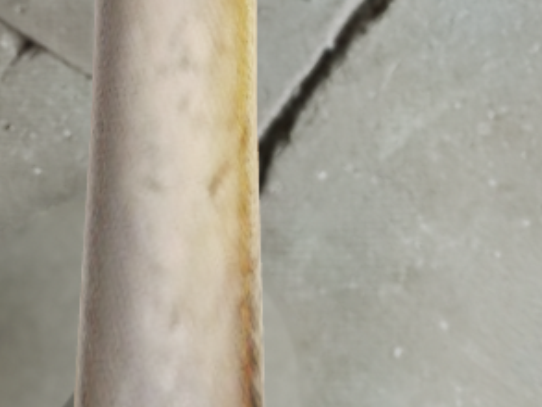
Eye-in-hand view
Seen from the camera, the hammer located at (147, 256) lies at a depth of 10.8 cm.
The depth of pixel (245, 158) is 11.7 cm.
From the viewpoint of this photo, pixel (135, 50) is 11.6 cm away.
